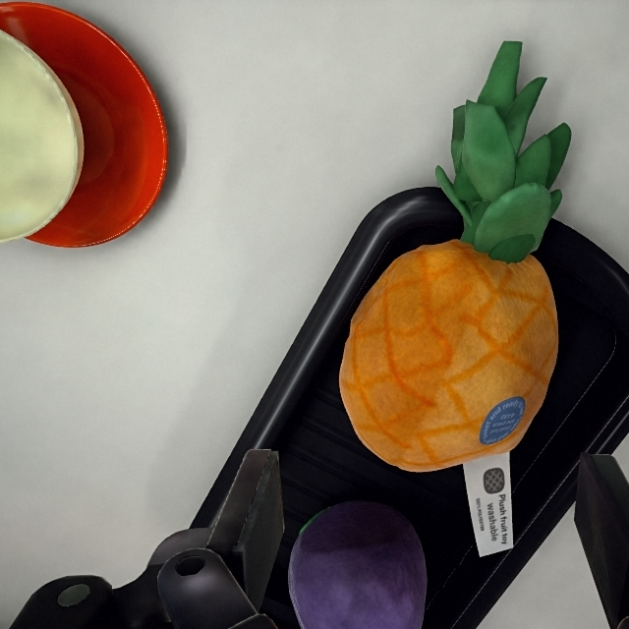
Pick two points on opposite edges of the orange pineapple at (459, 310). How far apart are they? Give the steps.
Physical size ≈ 16.1 cm
Opposite edges: (422, 471), (521, 50)
Apparent size = √((521 - 422)² + (471 - 50)²) = 432 px
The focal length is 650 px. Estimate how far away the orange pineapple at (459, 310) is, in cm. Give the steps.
Depth = focal length · physical size / apparent size = 650 · 16.1 / 432 = 24.2 cm
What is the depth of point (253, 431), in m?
0.29
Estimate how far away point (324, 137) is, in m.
0.28
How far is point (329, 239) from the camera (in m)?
0.30
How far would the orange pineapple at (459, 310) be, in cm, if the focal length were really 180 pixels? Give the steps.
Depth = focal length · physical size / apparent size = 180 · 16.1 / 432 = 6.7 cm
